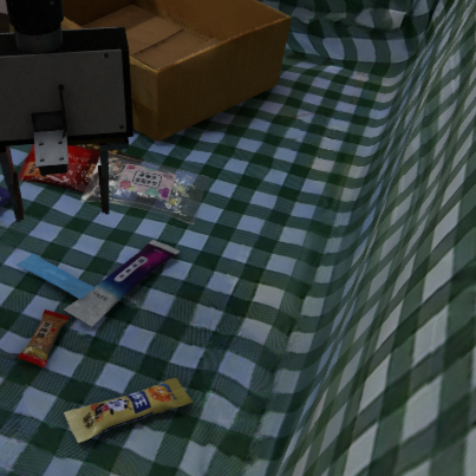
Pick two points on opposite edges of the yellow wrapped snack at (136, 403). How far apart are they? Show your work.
Real size ≈ 11.3 cm
Edges: (69, 428), (182, 387)
Size in the image = √((182 - 69)² + (428 - 387)²) = 120 px
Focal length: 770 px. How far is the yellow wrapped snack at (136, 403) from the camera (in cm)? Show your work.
Depth = focal length × real size / size in the image = 770 × 11.3 / 120 = 72.5 cm
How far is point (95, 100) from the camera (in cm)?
64.3
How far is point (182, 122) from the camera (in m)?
1.082
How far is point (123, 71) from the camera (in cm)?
63.0
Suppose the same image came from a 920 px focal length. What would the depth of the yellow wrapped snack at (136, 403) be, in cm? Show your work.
Depth = focal length × real size / size in the image = 920 × 11.3 / 120 = 86.6 cm
